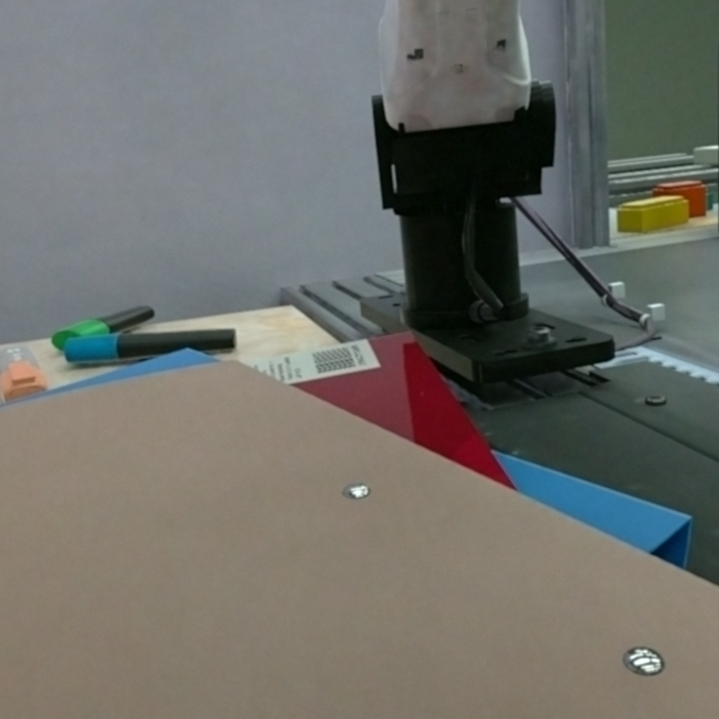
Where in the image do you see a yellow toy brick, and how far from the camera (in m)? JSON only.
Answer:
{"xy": [647, 218], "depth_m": 0.884}

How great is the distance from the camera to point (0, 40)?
67.7 cm

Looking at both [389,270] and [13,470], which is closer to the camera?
[13,470]

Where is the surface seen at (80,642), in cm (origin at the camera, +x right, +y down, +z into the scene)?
(-5.3, 5.4, 16.6)

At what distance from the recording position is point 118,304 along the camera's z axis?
74.1cm

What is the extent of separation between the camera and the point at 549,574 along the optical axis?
17.5cm

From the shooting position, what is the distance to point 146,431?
0.25 meters

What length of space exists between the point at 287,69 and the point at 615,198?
2.113 feet

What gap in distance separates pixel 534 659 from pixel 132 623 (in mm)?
77

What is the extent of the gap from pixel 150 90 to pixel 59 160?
9.5 cm

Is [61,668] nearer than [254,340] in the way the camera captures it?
Yes

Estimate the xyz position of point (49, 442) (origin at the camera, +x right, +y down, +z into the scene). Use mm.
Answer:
(-87, 23, 244)

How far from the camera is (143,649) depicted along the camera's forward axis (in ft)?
0.54

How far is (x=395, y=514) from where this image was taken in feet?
0.66

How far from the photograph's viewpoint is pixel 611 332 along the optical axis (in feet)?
1.60

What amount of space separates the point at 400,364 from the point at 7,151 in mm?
480

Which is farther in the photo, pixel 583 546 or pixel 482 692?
pixel 583 546

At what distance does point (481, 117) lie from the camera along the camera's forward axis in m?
0.38
